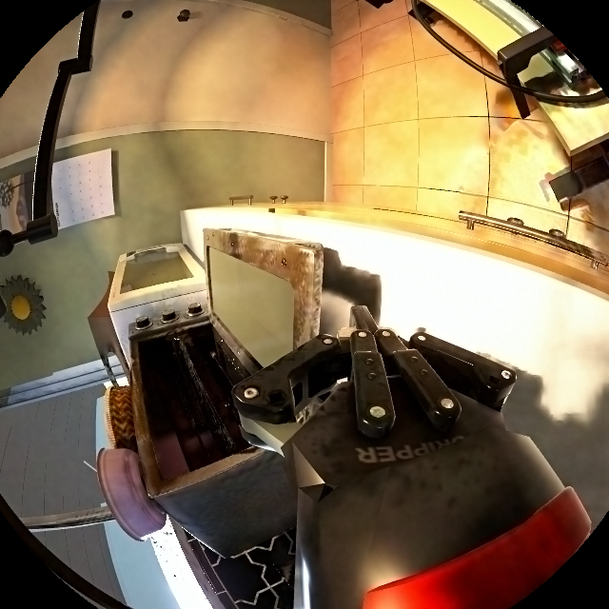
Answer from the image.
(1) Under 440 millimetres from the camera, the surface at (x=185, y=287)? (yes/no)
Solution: No.
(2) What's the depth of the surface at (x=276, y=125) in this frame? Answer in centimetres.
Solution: 114.3 centimetres.
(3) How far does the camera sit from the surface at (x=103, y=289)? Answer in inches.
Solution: 36.2 inches.
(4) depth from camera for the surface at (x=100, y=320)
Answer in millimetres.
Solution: 488 millimetres.
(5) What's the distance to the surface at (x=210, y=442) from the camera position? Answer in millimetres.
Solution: 523 millimetres.
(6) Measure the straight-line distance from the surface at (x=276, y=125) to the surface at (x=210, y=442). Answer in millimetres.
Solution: 1461 millimetres.
